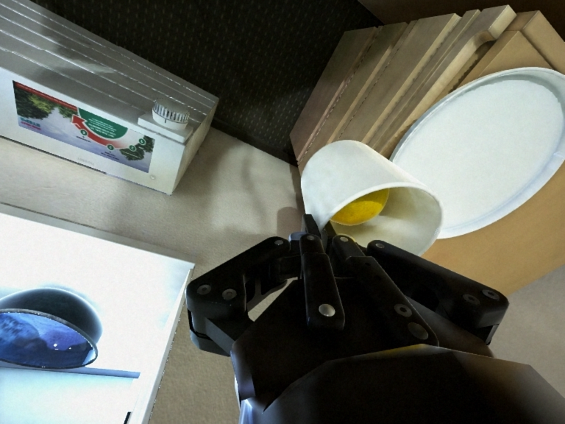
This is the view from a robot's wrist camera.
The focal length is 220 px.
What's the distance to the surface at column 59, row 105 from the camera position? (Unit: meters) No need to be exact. ~0.36 m
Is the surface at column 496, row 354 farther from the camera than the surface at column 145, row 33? nope
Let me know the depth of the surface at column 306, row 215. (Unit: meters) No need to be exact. ~0.16 m
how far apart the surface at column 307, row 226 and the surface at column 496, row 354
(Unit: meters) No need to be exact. ~0.81 m
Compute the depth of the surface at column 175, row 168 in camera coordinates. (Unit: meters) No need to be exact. ~0.44 m
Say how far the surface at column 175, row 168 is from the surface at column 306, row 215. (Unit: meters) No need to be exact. ~0.37 m
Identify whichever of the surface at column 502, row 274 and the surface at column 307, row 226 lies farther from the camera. the surface at column 502, row 274
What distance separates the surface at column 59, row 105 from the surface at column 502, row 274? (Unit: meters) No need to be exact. ~0.94 m
